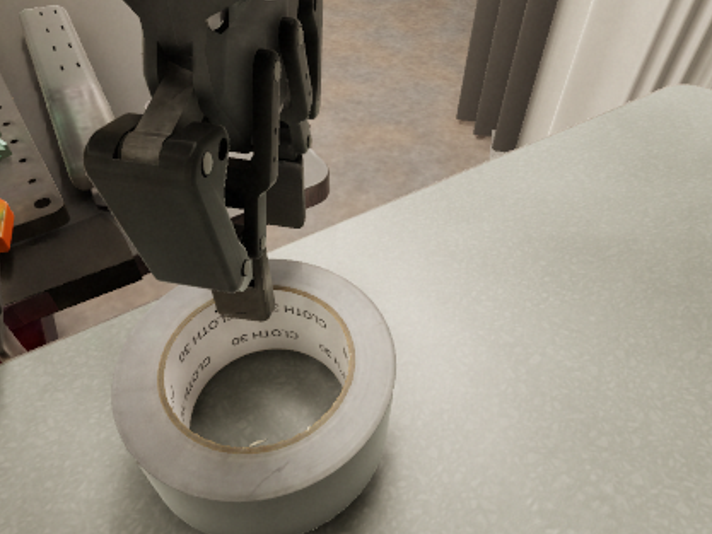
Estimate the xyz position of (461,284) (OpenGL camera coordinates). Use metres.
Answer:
(0.064, -0.010, -0.324)

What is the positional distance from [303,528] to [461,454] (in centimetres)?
8.0

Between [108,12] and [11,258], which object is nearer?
[11,258]

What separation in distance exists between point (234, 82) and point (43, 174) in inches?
10.43

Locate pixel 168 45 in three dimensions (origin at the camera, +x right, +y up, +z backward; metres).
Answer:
(-0.047, 0.056, -0.136)

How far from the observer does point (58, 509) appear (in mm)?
234

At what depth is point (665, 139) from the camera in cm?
43.3

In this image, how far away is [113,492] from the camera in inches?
9.43

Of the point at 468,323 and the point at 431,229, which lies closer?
the point at 468,323

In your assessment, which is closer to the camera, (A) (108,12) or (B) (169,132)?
(B) (169,132)

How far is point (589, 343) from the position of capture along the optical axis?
0.30 meters

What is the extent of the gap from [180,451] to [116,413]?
3.1 centimetres

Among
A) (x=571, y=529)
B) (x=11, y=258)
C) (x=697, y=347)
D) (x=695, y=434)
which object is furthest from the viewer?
(x=11, y=258)

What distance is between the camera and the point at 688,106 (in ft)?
1.53

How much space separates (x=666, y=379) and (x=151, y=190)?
274 millimetres

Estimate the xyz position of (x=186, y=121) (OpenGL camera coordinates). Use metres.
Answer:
(-0.042, 0.036, -0.136)

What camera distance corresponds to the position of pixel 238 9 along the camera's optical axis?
5.53 inches

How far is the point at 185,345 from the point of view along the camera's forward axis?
24.4 cm

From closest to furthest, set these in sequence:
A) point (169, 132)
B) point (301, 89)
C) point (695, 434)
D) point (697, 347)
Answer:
point (169, 132) → point (301, 89) → point (695, 434) → point (697, 347)

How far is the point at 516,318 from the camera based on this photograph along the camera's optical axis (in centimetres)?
30.7

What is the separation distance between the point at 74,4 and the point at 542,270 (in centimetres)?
53.5

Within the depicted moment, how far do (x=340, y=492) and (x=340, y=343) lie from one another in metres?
0.06

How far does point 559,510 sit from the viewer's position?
0.24m
